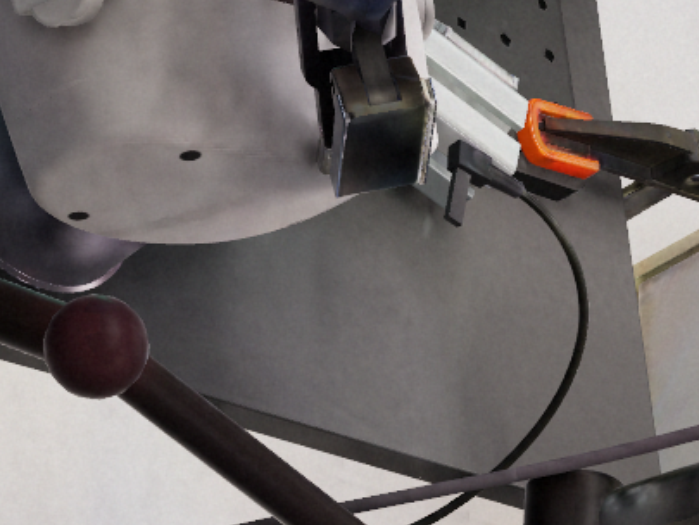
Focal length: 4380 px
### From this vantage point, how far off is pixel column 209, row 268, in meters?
1.66

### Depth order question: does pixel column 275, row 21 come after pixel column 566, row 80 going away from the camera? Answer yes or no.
no

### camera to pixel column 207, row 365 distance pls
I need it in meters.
1.64

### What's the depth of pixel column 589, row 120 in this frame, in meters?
1.81

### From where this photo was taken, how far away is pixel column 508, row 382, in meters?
1.76

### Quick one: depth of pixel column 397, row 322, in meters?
1.72

